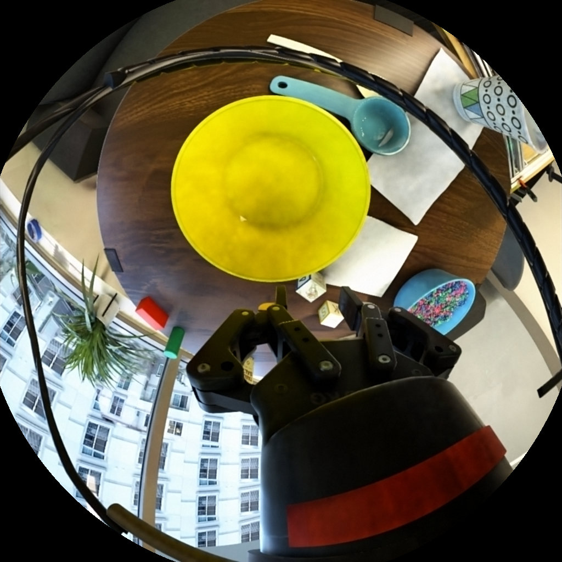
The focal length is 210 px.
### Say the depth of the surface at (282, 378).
Roughly 0.074m from the viewpoint.

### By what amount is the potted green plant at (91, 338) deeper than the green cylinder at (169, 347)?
Close to 0.115m.

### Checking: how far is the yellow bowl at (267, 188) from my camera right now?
The yellow bowl at (267, 188) sits about 0.214m away.

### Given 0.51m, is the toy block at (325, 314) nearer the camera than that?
Yep.

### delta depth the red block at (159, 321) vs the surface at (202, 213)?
0.141m, approximately.

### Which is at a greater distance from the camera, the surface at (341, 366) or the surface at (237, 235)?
That would be the surface at (237, 235).

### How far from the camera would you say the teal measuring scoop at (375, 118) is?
It's 0.156m away.

